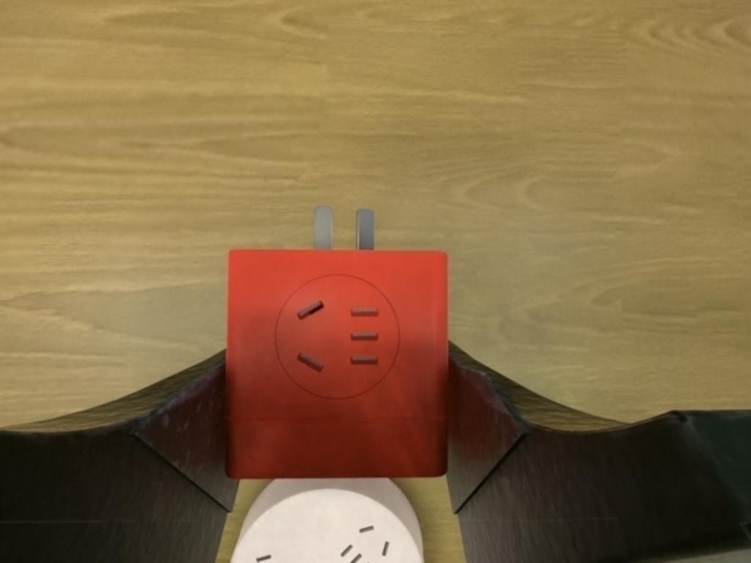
Give me the width of the red cube socket near [367, 386], please. [meters] Answer in JSON.
Answer:
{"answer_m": 0.058}
Checking: how far is the red cube socket near [367, 386] from my camera right now? [meters] Answer in JSON.
Answer:
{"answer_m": 0.101}
